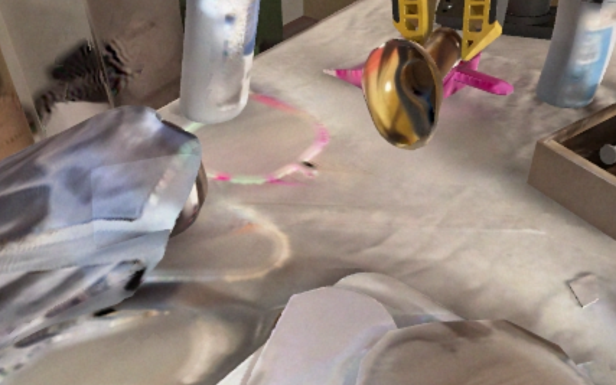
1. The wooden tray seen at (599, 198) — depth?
43.9 cm
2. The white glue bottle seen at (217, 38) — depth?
53.8 cm
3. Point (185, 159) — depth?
41.2 cm
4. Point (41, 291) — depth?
38.1 cm
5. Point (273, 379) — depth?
33.8 cm
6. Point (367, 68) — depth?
41.2 cm
